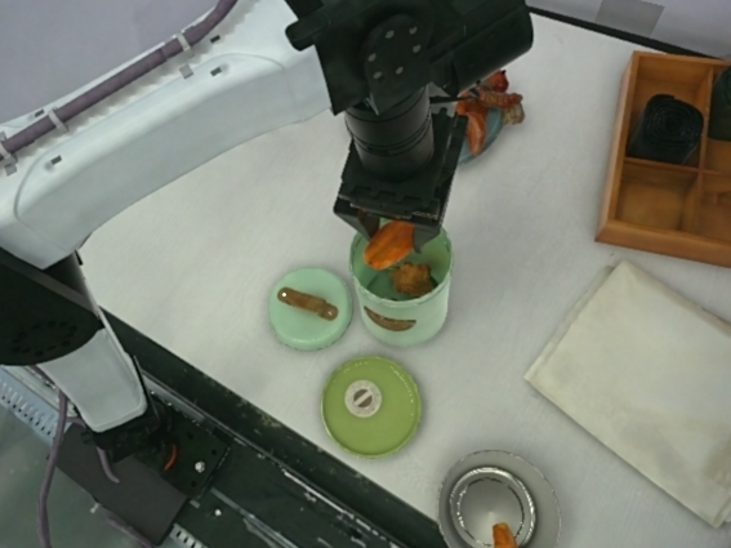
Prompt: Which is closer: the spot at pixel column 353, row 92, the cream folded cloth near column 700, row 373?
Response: the spot at pixel column 353, row 92

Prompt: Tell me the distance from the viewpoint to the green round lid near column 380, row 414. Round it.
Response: ~64 cm

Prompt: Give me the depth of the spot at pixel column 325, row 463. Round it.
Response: ~65 cm

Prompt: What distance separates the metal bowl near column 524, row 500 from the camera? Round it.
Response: ~60 cm

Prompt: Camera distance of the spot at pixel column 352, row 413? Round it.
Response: ~65 cm

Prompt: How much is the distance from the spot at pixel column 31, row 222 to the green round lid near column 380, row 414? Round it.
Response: ~47 cm

